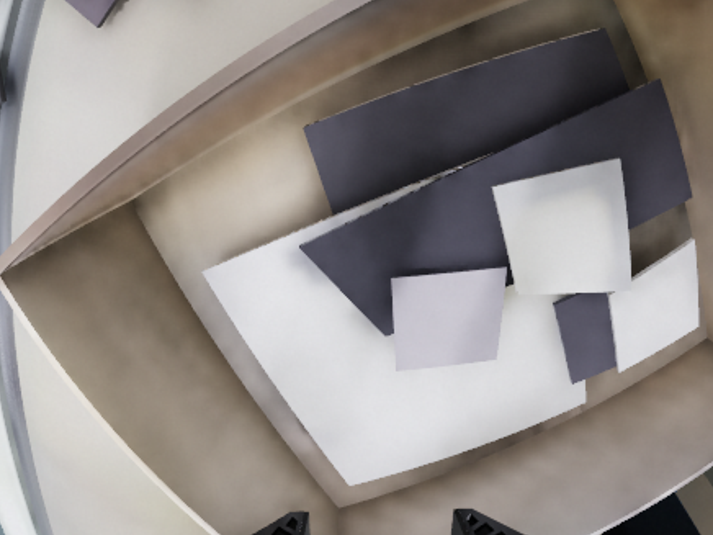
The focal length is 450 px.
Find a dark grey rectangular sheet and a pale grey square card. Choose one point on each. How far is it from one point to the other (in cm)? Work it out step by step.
Dark grey rectangular sheet: pixel (476, 133), depth ≈ 13.3 cm
Pale grey square card: pixel (440, 314), depth ≈ 14.6 cm
Difference in the image plane ≈ 5.9 cm
Depth difference = 14.6 − 13.3 = 1.3 cm
Distance = √(difference in the image plane² + depth difference²) = √(5.9² + 1.3²) = 6.0 cm
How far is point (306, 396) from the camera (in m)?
0.167
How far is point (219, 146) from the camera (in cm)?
15.0
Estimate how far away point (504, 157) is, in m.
0.128
